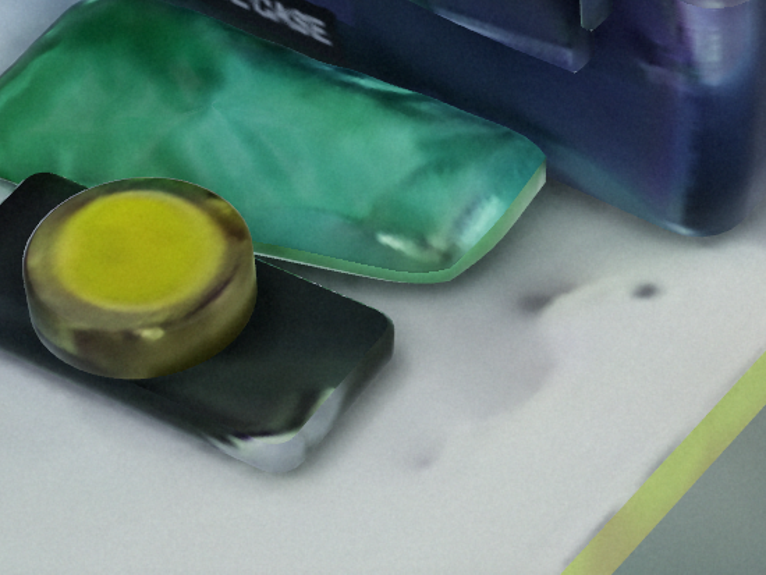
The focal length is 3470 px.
For the yellow tape roll, the width is 70mm.
The actual distance between the green pouch seen at (x=425, y=219) and the yellow tape roll seen at (x=133, y=276) is close to 97mm.
